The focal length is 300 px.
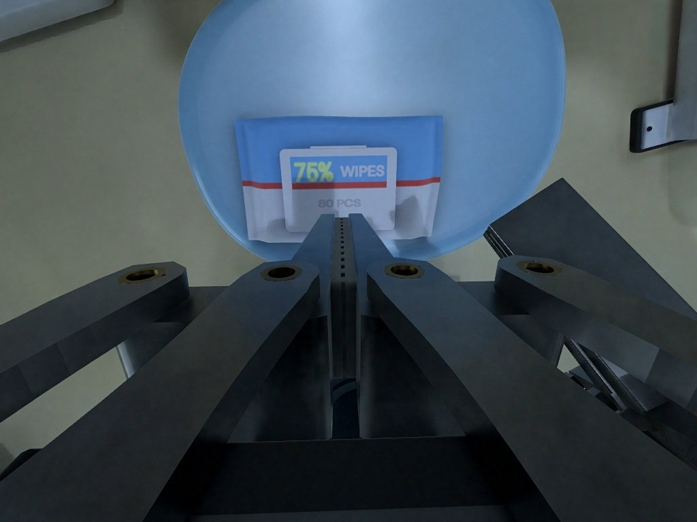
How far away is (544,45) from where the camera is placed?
237 mm

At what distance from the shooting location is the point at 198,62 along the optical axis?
9.27 inches

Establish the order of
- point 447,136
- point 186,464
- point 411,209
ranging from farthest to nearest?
1. point 447,136
2. point 411,209
3. point 186,464

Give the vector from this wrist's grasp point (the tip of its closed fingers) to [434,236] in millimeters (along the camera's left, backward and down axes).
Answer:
(-83, -180, -19)

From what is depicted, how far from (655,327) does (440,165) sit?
244 millimetres

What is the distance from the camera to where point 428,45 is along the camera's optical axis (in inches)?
9.50

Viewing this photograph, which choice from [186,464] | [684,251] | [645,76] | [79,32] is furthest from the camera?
[684,251]

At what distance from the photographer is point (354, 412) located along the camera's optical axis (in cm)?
52.1

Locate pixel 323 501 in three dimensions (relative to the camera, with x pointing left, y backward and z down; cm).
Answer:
(0.2, -2.0, 1.6)

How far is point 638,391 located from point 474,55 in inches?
10.31

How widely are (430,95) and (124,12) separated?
2.277ft

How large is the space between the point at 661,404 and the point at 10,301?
3.885 feet

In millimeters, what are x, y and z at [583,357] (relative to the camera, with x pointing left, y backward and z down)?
(-68, -87, 28)

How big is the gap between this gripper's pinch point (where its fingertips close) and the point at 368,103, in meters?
0.199

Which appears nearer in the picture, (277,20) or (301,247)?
(301,247)

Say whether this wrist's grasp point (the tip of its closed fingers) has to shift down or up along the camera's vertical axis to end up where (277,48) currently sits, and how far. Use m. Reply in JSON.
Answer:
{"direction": "up", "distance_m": 0.162}

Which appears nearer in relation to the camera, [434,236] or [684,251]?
[434,236]

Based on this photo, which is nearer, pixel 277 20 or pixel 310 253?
pixel 310 253

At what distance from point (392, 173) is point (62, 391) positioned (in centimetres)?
116.6

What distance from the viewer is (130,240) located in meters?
0.737

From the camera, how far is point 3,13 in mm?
508

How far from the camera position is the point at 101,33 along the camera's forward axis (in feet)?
1.966

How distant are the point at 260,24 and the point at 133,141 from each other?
599 mm

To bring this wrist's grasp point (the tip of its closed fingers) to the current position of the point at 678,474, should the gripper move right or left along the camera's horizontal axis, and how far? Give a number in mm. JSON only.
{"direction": "right", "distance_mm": 21}

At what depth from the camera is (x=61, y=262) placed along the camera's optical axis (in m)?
0.752

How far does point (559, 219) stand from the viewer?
0.275 feet

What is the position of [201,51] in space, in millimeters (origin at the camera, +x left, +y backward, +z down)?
(113, -233, -161)
